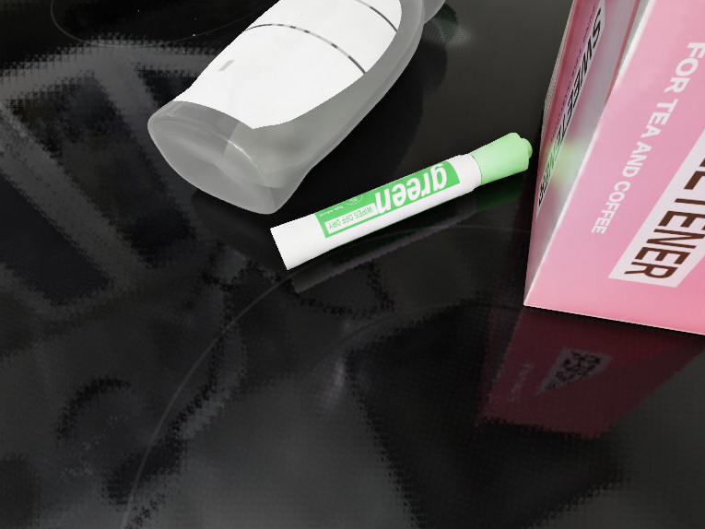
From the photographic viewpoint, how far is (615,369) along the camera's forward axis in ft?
0.549

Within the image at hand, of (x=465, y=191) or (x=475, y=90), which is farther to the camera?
(x=475, y=90)

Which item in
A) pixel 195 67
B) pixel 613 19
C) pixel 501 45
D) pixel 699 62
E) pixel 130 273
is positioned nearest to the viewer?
pixel 699 62

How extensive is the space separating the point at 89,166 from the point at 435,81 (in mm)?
197

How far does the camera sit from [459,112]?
25.0 centimetres

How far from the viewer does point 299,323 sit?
19.1 centimetres

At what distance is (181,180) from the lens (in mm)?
245

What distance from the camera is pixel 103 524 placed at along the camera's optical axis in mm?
158

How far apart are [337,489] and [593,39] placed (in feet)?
0.521

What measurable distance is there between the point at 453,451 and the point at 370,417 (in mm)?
30

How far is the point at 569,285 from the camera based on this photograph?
165mm

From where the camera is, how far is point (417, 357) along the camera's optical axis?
0.178 meters

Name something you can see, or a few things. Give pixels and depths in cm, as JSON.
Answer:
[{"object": "clear plastic bottle", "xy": [275, 140], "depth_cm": 18.9}, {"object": "green marker", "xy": [429, 191], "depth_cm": 20.2}]

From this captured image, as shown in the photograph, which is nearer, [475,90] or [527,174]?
[527,174]

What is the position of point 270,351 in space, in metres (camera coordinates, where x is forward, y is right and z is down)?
(0.186, -0.032, 0.034)

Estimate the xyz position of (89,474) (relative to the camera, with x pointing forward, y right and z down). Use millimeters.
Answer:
(167, -93, 74)

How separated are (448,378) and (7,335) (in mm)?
186

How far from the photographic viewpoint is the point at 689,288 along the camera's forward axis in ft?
0.494
